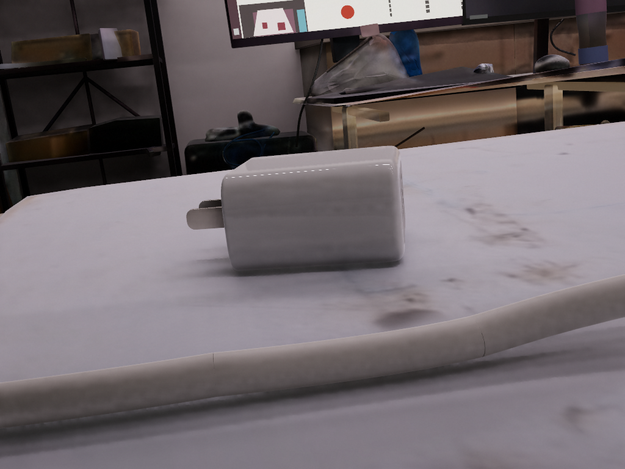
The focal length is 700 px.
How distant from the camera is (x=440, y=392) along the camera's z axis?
0.116 m

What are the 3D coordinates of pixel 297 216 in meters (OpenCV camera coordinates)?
(-0.004, -0.005, 0.187)

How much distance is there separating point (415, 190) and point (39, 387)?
202mm

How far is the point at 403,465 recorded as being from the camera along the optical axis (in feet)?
0.318

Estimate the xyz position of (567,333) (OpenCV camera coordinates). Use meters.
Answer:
(0.049, 0.019, 0.135)

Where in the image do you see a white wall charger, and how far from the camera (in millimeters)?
(320, 190), 185 millimeters

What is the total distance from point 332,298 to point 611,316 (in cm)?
6.6

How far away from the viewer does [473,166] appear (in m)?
0.337

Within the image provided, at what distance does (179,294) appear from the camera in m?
0.184

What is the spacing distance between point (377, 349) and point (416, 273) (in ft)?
0.211

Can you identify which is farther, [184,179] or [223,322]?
[184,179]

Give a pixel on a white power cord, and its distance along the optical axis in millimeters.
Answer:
[594,300], 123 millimeters

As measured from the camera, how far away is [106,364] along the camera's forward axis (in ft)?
0.469

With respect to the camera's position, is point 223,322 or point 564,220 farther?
point 564,220

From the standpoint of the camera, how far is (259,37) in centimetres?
168.2

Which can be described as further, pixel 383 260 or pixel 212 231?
pixel 212 231

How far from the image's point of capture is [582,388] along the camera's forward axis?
113mm

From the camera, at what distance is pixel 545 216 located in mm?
226

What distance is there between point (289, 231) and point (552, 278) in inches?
2.68
